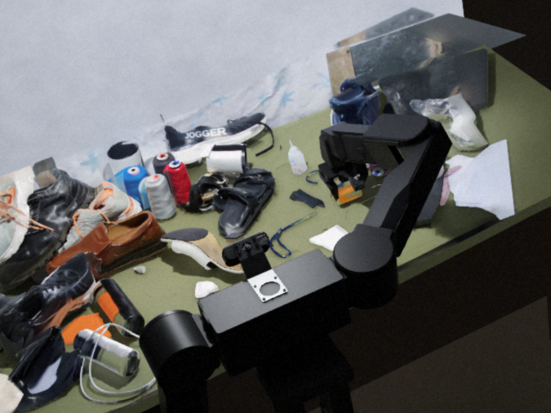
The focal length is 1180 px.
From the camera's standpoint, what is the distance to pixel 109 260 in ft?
9.202

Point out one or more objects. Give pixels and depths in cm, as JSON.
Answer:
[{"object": "white paper sheet", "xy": [466, 185], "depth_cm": 284.6}, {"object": "grey thread spool", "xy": [156, 195], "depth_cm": 291.2}, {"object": "black work boot", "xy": [40, 243], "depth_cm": 280.8}]

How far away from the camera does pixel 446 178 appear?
2.884m

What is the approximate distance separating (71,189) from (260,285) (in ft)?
2.691

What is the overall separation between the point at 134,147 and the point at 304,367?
1070 millimetres

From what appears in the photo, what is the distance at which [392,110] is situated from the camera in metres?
3.114

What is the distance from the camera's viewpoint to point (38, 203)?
2847mm

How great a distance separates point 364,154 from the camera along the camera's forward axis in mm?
2656

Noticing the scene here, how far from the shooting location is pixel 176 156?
10.115 feet

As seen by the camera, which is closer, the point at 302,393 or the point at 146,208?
the point at 302,393

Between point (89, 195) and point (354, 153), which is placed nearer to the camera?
point (354, 153)

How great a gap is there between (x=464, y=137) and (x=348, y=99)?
0.308m

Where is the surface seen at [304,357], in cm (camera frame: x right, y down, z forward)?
(5.5, 28.4, 223.2)

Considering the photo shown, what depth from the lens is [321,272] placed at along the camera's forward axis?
223.6cm

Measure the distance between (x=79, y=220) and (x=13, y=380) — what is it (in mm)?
488

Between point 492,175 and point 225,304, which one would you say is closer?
point 225,304

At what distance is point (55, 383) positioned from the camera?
2.553 metres

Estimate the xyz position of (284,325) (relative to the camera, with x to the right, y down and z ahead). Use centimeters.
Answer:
(1.7, 22.2, 221.1)
